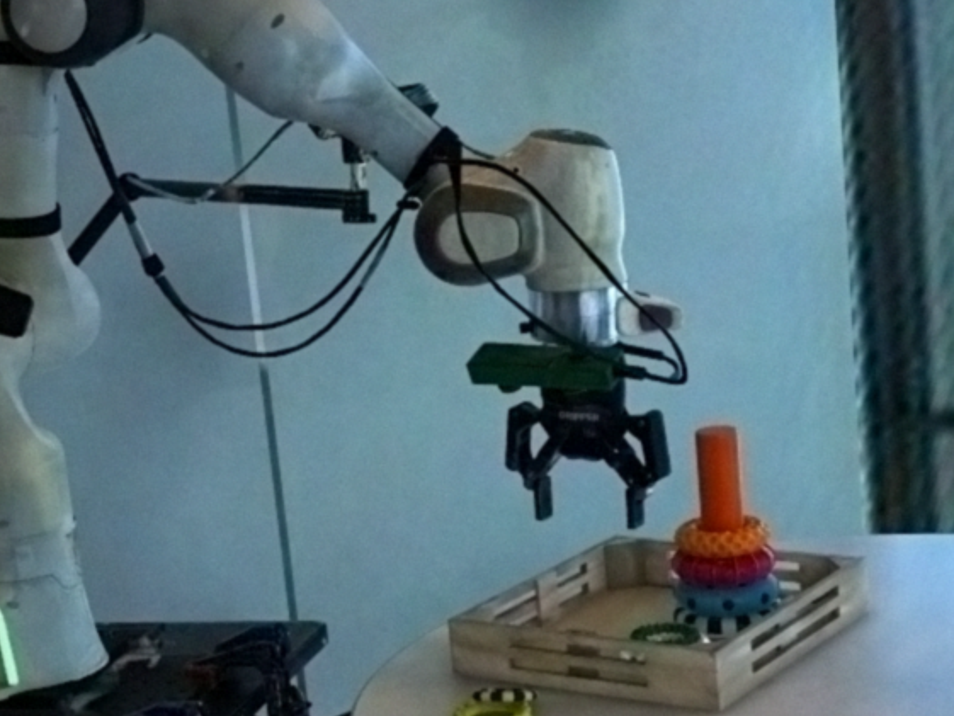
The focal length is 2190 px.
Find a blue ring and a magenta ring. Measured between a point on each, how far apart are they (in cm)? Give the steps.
Blue ring: at (684, 594), depth ≈ 205.6 cm
Magenta ring: at (757, 560), depth ≈ 203.5 cm
Difference in the image plane ≈ 7.3 cm
Depth difference = 205.6 − 203.5 = 2.1 cm
Distance = √(difference in the image plane² + depth difference²) = √(7.3² + 2.1²) = 7.6 cm
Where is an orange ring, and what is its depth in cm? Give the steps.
Location: (718, 541)
Edges: (673, 538), (770, 535)
Span in pixels = √((770 − 673)² + (538 − 535)²) = 97 px
Real span ≈ 9.0 cm
Depth = focal length × real span / span in pixels = 2190 × 9.0 / 97 = 203.2 cm
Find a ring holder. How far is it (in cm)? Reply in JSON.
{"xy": [716, 478], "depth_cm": 203.4}
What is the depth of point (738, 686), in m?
1.903
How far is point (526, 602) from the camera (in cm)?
212.7
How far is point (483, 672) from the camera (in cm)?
202.3
